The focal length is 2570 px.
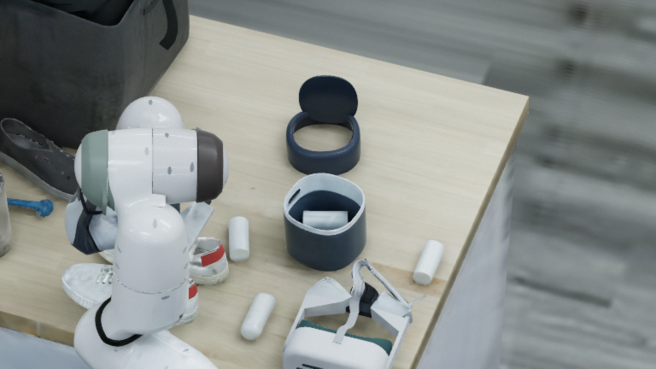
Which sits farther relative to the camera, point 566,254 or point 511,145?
point 566,254

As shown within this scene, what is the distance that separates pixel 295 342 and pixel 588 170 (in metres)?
1.750

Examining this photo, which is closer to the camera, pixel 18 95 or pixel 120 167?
pixel 120 167

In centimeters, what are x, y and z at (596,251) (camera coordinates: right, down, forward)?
(59.1, 14.8, 566.1)

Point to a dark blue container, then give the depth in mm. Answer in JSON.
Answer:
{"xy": [318, 252], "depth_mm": 4424}

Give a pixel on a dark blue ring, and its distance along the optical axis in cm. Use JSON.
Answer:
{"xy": [331, 96], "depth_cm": 464.1}

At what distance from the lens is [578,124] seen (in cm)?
594.3

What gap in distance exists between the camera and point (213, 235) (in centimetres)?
452.4

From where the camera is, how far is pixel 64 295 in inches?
174.27

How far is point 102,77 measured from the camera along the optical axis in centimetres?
451.9

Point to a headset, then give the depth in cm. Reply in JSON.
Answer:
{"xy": [349, 348], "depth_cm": 422.3}

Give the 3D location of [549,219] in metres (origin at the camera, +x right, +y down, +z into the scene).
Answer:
(0.494, 0.079, 5.730)

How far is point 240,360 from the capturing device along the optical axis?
4320mm

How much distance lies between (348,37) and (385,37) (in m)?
0.090

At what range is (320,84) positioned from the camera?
4.624 m

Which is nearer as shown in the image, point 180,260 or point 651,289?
point 180,260

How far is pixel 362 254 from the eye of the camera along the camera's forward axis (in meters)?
4.488

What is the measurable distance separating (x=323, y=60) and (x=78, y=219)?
0.960 m

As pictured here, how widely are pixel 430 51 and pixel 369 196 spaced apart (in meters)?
1.580

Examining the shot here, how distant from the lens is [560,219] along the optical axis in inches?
225.64
